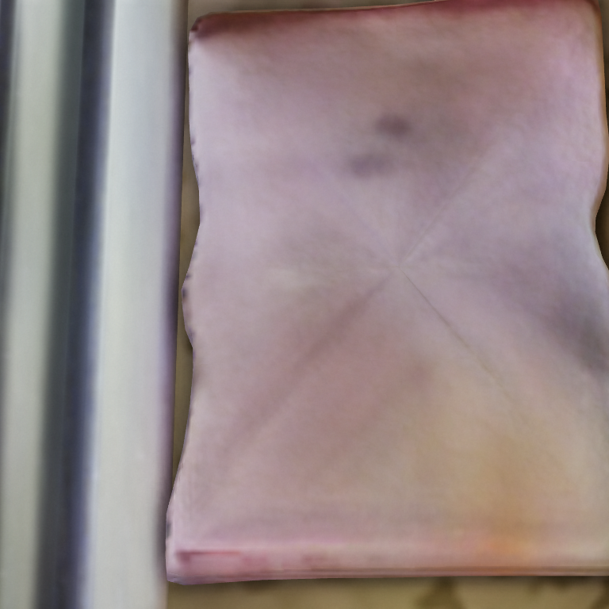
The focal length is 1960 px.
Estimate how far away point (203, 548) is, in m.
0.342
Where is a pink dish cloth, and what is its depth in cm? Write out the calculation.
Location: (429, 435)
Opposite edges: (389, 4), (402, 577)
Apparent span = √((402 − 389)² + (577 − 4)²) = 573 px
Real span ≈ 10.9 cm
Distance from the camera = focal length × real span ÷ apparent span = 1960 × 10.9 ÷ 573 = 37.3 cm
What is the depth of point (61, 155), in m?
0.380
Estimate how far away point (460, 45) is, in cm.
37.3
